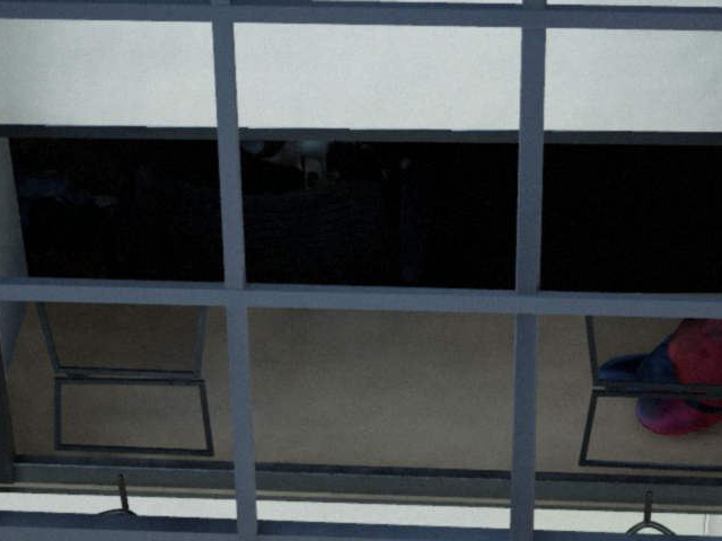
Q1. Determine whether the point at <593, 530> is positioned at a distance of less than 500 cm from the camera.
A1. Yes

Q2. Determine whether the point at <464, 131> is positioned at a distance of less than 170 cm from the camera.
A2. No

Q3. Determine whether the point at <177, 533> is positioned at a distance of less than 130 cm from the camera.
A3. No

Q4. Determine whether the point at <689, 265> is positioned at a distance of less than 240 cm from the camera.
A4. No

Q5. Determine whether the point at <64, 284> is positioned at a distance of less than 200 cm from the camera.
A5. No

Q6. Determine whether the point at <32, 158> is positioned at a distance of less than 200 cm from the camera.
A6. No

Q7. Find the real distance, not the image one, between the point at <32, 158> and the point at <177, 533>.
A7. About 153 cm

